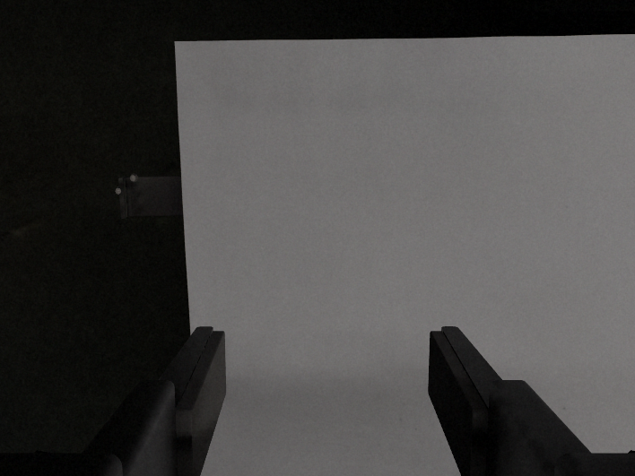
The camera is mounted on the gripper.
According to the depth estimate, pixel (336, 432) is 354 mm from the camera.
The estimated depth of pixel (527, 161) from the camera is 336 mm.
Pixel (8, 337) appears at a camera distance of 1021 mm.
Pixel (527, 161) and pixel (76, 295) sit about 835 mm from each other.
